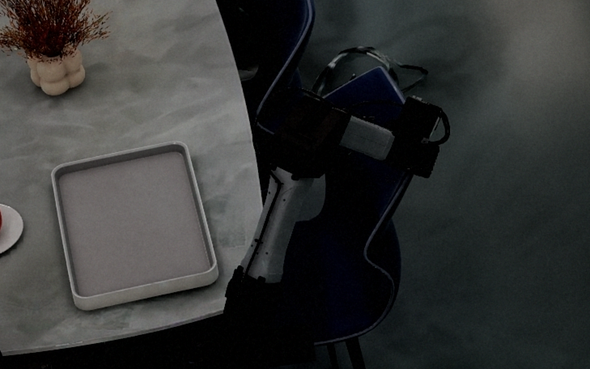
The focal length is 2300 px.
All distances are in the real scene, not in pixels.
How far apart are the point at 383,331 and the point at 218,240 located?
907 millimetres

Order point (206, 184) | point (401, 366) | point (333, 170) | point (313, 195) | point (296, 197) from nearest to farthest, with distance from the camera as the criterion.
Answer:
point (296, 197) < point (206, 184) < point (333, 170) < point (401, 366) < point (313, 195)

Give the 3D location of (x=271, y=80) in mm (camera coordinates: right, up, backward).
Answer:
(-51, 227, -5007)

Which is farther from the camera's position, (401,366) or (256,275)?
(401,366)

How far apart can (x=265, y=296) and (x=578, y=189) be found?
161.1 centimetres

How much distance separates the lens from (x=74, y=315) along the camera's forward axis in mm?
4123

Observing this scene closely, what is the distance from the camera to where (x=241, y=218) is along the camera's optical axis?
4.281 metres

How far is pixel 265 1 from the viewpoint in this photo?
16.071ft

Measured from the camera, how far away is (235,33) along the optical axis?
574.8 centimetres

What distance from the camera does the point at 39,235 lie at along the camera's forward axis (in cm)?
430.1

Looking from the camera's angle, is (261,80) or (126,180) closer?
(126,180)

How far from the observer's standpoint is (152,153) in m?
4.417

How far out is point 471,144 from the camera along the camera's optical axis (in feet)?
18.075

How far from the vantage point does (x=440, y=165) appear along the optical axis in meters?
5.462

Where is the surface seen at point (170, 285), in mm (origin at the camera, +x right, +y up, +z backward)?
(-224, -181, -4125)

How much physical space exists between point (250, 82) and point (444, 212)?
0.595m

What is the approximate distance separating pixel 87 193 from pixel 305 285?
0.483 metres
